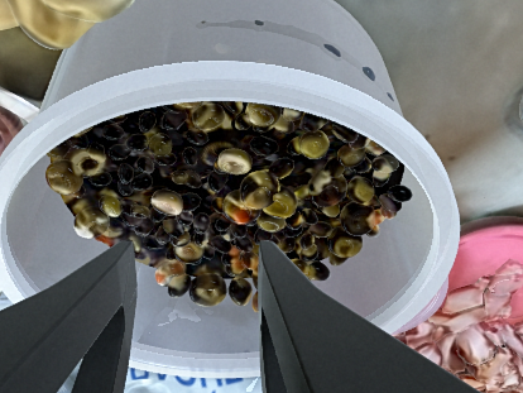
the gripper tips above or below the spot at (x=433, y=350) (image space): above
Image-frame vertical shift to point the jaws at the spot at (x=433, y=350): down
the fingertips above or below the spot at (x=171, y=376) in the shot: above
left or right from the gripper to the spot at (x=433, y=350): right
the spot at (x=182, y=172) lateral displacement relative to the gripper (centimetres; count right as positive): -1.6
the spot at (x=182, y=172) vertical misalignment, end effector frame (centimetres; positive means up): -4.8
